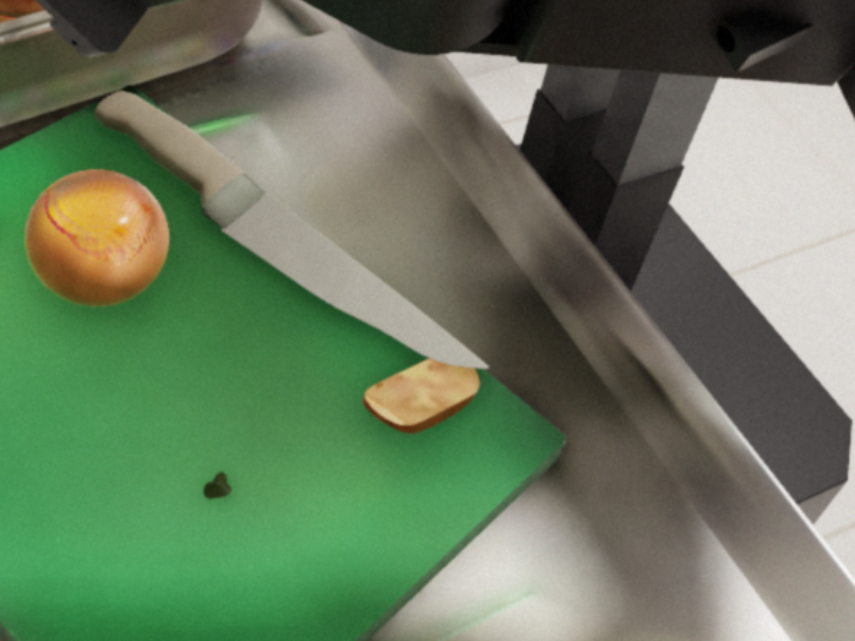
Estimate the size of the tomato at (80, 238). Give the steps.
Actual size ≈ 6.7 cm
Endpoints: (24, 238), (168, 238)
Size in the image = 168 - 24 = 144 px
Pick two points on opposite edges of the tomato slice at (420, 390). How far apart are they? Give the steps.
Actual size ≈ 3.0 cm
Endpoints: (409, 367), (437, 423)
Size in the image = √((437 - 409)² + (423 - 367)²) = 63 px
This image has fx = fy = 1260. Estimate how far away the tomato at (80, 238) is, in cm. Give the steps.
Depth = focal length × actual size / size in the image = 1260 × 6.7 / 144 = 58.6 cm
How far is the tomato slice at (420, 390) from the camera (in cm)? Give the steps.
Depth = focal length × actual size / size in the image = 1260 × 3.0 / 63 = 60.0 cm
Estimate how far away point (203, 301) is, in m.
0.631
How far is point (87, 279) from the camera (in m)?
0.584
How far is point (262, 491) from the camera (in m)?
0.565
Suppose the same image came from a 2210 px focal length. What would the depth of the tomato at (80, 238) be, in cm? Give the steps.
Depth = focal length × actual size / size in the image = 2210 × 6.7 / 144 = 102.8 cm
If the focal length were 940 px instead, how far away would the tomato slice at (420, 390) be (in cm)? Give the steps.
Depth = focal length × actual size / size in the image = 940 × 3.0 / 63 = 44.8 cm
